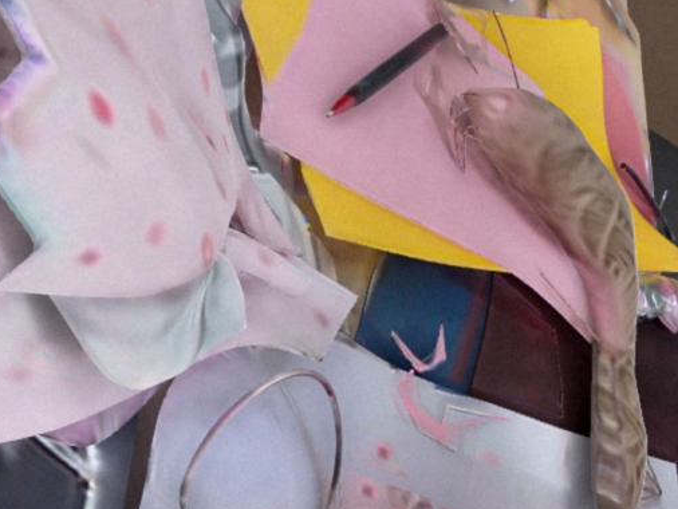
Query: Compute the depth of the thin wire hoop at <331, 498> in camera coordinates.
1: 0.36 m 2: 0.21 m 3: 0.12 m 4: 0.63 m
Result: 1
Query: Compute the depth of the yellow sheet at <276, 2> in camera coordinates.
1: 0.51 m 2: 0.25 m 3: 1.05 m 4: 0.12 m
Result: 1
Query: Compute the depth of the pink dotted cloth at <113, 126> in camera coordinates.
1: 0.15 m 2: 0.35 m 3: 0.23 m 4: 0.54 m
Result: 3
